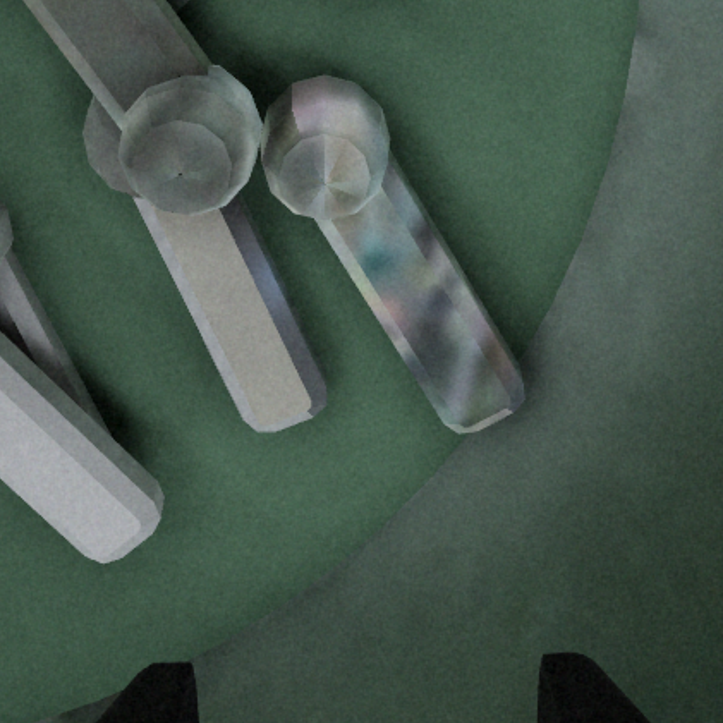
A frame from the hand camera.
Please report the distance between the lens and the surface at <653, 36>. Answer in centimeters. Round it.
20 centimeters
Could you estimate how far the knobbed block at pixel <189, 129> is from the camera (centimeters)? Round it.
18 centimeters
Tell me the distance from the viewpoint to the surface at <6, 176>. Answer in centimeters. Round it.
21 centimeters
